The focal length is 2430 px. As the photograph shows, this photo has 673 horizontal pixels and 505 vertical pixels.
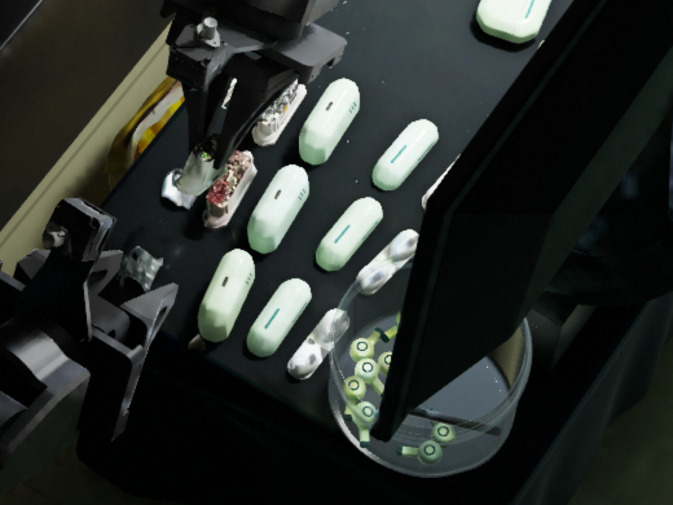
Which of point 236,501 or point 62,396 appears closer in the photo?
point 62,396

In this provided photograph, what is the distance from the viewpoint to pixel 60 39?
1.790 metres

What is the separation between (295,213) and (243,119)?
0.149 metres

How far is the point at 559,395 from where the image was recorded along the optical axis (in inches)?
61.36

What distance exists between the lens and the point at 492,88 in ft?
5.450

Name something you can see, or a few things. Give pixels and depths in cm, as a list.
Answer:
- monitor [597,137]: 123.6 cm
- pale green casing [259,336]: 156.3 cm
- pale green bottom shell [232,286]: 156.1 cm

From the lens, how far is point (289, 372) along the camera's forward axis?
156.4 cm

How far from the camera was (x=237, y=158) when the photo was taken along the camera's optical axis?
1608mm

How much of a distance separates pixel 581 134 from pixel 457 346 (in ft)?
0.538

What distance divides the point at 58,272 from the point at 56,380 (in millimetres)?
58

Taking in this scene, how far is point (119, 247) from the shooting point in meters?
1.606

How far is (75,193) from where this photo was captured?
1930 mm

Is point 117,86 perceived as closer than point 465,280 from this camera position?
No

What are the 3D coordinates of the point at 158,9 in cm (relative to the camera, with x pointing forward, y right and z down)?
(192.9, -14.1, -19.2)

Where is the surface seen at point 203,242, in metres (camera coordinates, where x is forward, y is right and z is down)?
(1.608, -0.088, -0.006)

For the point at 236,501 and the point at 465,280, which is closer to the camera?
the point at 465,280

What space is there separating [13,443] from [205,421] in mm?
492

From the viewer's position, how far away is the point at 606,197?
1402 millimetres
